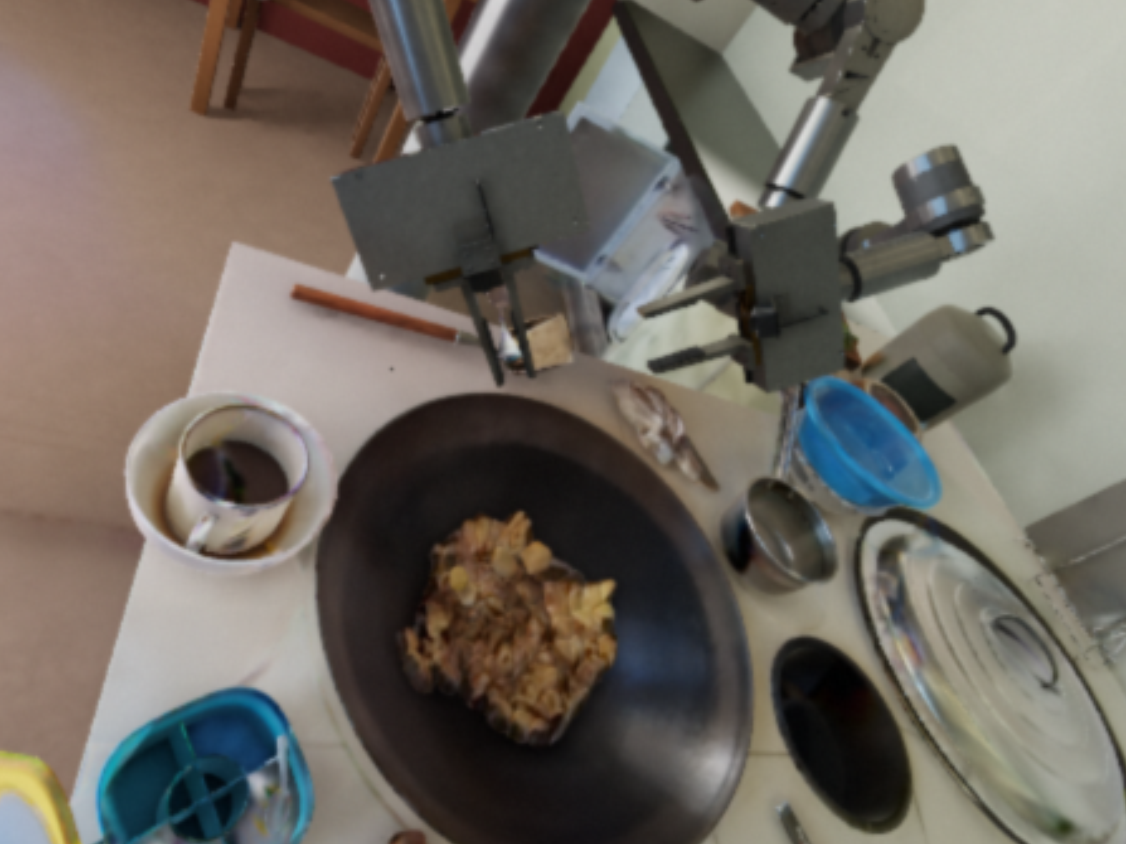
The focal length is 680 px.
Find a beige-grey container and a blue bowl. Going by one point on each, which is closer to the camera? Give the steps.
Beige-grey container: at (971, 361), depth: about 141.9 cm
Blue bowl: at (847, 434), depth: about 128.0 cm
Compare the depths: 128.0 < 141.9
Closer: blue bowl
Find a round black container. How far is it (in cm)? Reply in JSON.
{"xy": [819, 686], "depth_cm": 102.1}
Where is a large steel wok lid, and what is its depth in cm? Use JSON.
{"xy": [1031, 711], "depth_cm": 102.1}
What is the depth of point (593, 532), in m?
1.002
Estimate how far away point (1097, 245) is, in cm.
156.4
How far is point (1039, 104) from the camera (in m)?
1.755
